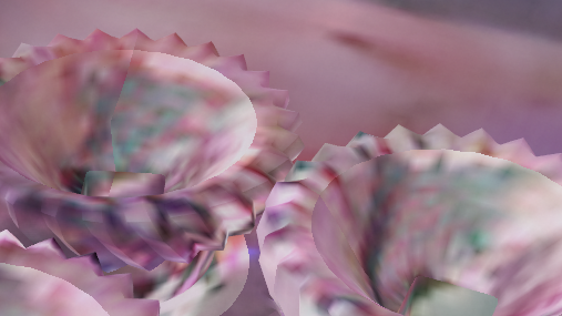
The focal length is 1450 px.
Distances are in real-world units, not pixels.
1. How far is it from point [455, 218] over to point [431, 292]?
0.013 meters
2. Depth estimate for point [354, 151], please.
0.242 meters
3. Determine the distance from point [170, 197] to point [26, 79].
0.045 meters
4. Compute the depth of point [170, 197] in camera coordinates.
0.229 meters
5. Could you estimate how far point [123, 257] is from the camera?
0.228 meters
6. At what distance from the camera does point [369, 262] appear?
0.235 meters
7. What's the distance to point [455, 218] from the camera position?
0.243 meters
8. From the camera, how far is point [431, 292]?
0.244 meters
